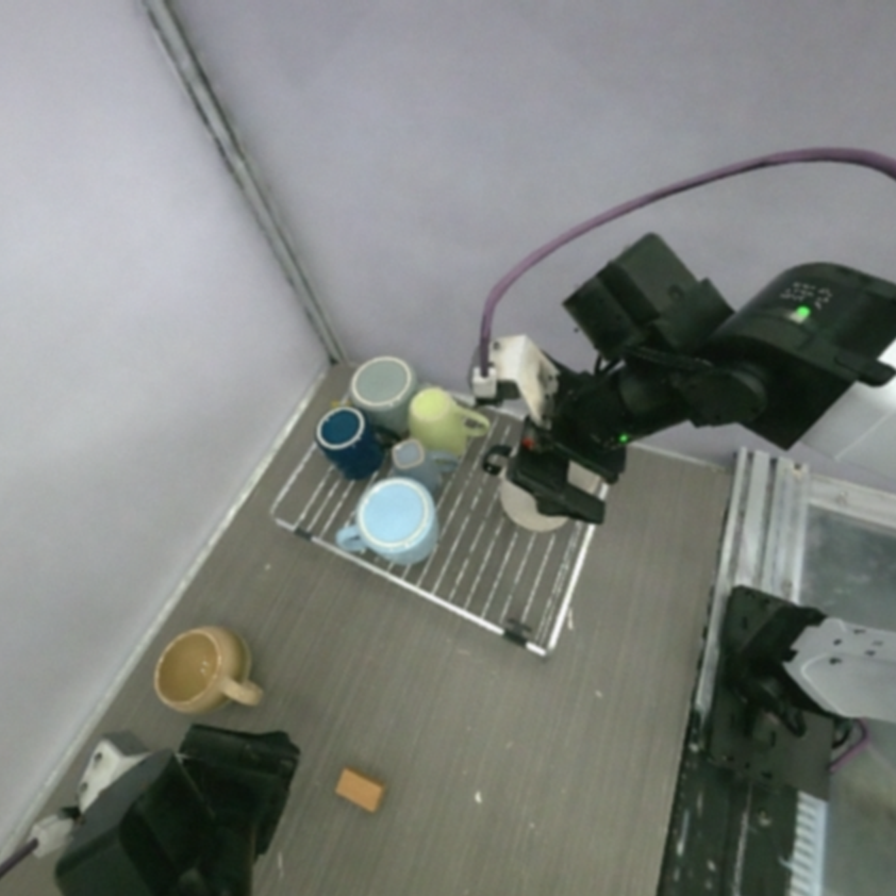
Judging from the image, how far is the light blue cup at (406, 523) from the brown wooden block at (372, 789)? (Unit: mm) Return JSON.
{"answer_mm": 306}
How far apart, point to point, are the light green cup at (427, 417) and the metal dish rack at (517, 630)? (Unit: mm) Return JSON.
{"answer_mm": 287}
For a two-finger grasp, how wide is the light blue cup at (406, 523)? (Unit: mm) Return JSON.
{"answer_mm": 110}
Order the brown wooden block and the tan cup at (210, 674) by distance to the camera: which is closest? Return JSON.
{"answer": "brown wooden block"}
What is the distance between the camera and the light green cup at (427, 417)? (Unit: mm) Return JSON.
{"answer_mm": 588}
